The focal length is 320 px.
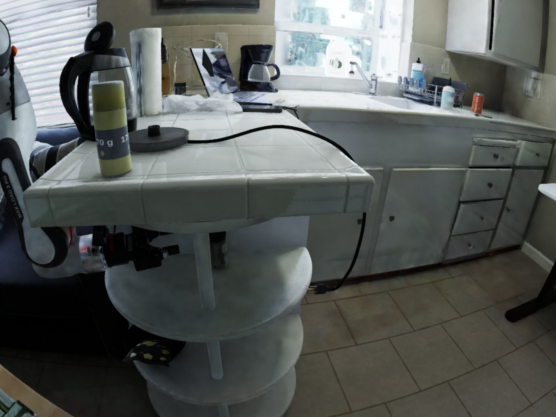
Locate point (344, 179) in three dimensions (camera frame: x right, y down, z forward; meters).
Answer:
(0.102, -0.045, 0.494)

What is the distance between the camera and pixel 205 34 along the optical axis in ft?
5.00

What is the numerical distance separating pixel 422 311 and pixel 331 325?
49.3 cm

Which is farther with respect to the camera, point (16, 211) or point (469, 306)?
point (469, 306)

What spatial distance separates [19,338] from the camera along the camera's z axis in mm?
1021

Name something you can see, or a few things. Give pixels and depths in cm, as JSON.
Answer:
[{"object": "black cord", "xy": [191, 141], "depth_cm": 65.1}, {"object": "white plastic bag", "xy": [175, 106], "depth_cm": 96.0}, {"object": "yellow cylindrical container", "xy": [117, 130], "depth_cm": 44.4}]

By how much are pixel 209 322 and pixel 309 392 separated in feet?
2.30

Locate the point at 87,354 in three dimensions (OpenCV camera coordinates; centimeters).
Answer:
(-80.6, 62.8, 112.2)

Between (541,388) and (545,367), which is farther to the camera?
(545,367)

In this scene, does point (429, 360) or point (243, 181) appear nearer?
point (243, 181)

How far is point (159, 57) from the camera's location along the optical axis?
910 millimetres

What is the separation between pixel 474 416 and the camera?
3.003 ft

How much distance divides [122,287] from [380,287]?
1358mm

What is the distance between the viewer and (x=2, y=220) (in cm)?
109.4

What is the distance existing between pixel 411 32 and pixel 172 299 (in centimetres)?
198.7

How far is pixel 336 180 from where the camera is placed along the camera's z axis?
49.1cm

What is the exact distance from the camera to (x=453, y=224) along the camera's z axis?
1658 millimetres

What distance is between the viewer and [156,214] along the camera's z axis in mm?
455
